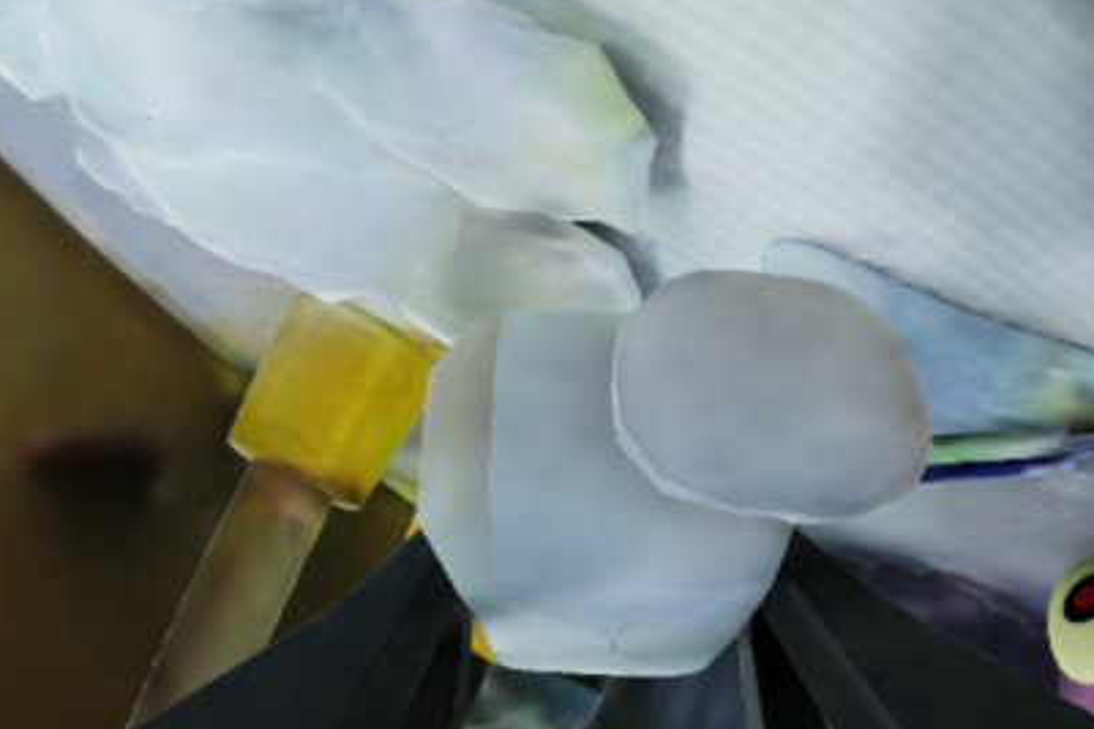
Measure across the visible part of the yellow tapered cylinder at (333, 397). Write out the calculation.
Real size ≈ 6.4 cm
Edge pixels: (293, 474), (376, 316)
Size in the image = sqrt((376 - 293)^2 + (474 - 316)^2) = 178 px
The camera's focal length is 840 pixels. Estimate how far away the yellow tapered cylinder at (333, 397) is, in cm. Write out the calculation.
Depth = focal length * real size / size in the image = 840 * 6.4 / 178 = 30.2 cm
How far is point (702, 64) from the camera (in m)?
0.151
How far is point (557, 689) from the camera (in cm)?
25.3
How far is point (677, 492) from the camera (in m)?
0.070
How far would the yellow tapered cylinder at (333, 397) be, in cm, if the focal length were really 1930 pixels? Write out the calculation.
Depth = focal length * real size / size in the image = 1930 * 6.4 / 178 = 69.4 cm
